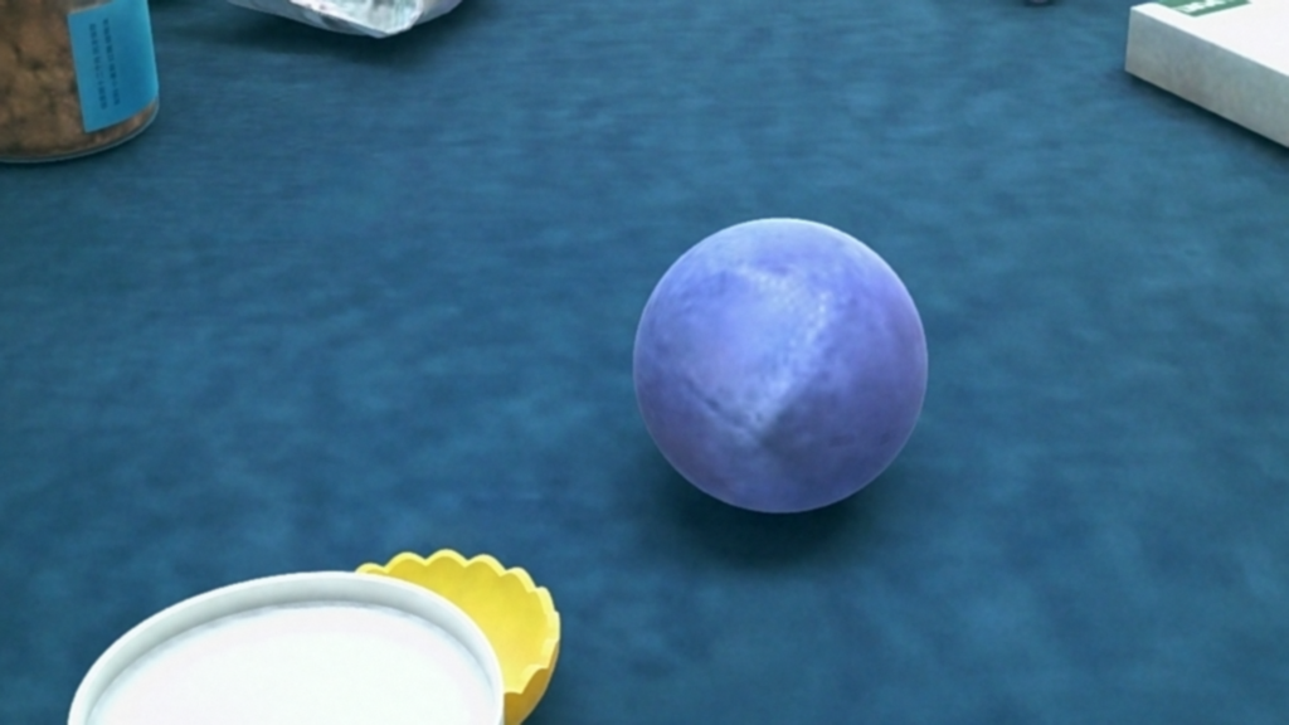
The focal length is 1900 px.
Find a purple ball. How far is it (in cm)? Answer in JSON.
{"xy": [737, 392], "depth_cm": 37.3}
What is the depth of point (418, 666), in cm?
24.5
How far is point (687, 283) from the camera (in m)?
0.386
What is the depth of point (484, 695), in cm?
24.0
